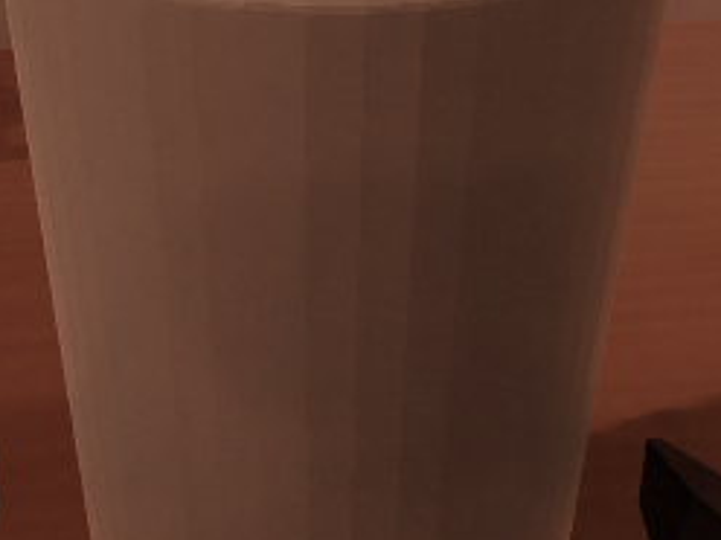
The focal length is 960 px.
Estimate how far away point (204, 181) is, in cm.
7.6
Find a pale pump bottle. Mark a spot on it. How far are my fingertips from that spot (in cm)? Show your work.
Where the fingertips would meet: pixel (318, 479), depth ≈ 12.9 cm
Pale pump bottle: pixel (417, 204), depth ≈ 7.6 cm
Ahead = object depth - fingertip depth = 7.6 - 12.9 = -5.3 cm
Right of the fingertips ≈ 0.8 cm
Down from the fingertips ≈ -3.8 cm
Distance = sqrt(ahead^2 + right^2 + down^2) = sqrt((-5.3)^2 + 0.8^2 + (-3.8)^2) = 6.6 cm
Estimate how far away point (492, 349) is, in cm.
8.7
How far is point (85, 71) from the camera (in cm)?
7.7
